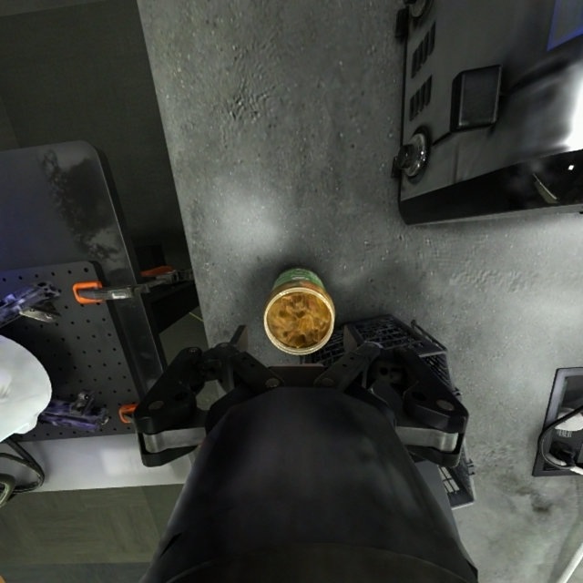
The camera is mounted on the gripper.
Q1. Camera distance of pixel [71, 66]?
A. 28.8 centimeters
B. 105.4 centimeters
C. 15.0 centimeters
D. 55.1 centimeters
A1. B.

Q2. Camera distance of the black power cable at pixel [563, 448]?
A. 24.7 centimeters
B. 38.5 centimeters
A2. B.

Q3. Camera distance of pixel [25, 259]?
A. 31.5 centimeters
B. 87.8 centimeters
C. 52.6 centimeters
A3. A.

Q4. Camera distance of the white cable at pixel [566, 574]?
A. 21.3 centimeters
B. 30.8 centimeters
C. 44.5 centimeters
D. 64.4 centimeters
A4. C.

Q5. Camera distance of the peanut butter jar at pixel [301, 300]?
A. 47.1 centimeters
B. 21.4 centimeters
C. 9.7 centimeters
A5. B.

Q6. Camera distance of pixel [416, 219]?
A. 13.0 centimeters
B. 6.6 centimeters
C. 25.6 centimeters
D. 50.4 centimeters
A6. C.

